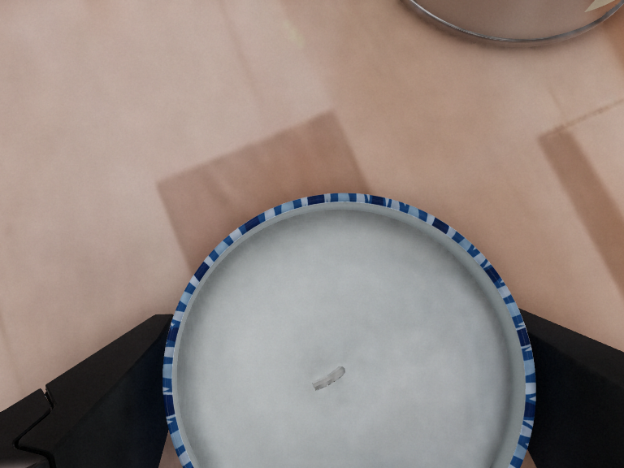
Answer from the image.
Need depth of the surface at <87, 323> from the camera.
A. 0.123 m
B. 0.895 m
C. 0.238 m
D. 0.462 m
A.
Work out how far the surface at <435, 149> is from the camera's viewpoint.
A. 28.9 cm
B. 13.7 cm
B.
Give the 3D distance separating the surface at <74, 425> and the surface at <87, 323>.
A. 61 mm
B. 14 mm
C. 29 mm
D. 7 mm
A.
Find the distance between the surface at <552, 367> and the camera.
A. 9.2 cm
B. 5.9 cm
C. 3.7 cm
A.
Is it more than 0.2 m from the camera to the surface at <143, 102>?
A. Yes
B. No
B.
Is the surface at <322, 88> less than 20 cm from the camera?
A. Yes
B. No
A.
